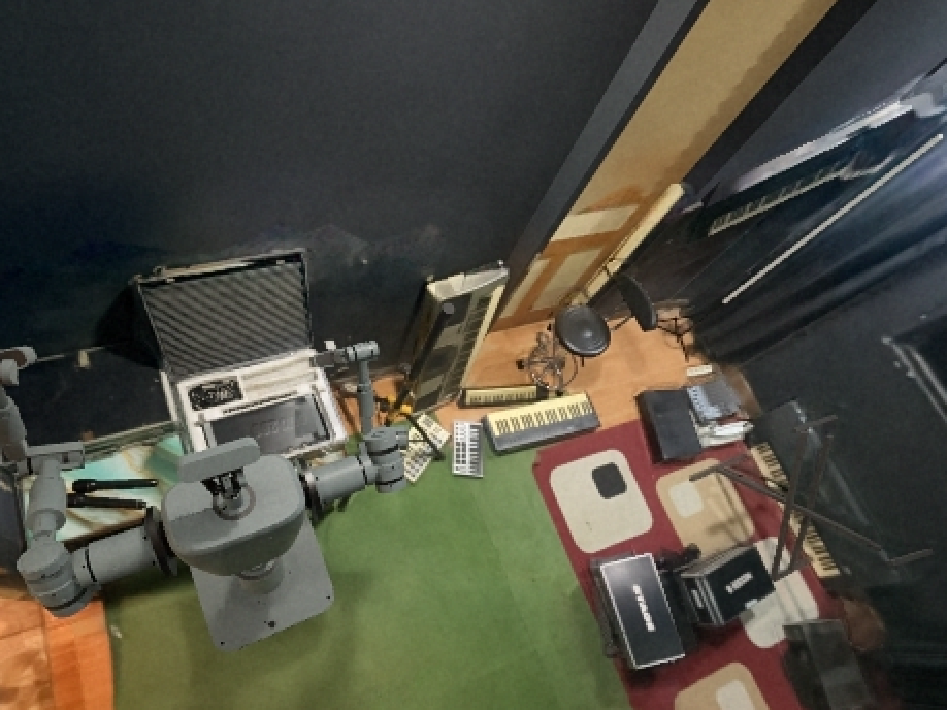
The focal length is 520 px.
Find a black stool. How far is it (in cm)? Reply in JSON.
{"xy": [591, 329], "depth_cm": 283.6}
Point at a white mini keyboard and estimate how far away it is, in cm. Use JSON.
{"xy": [465, 438], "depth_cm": 298.3}
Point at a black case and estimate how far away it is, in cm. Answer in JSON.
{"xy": [636, 591], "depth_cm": 264.1}
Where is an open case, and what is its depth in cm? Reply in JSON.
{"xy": [209, 308], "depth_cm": 173.9}
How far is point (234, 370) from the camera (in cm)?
194.5
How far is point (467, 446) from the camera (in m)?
2.965
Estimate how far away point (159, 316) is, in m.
1.685
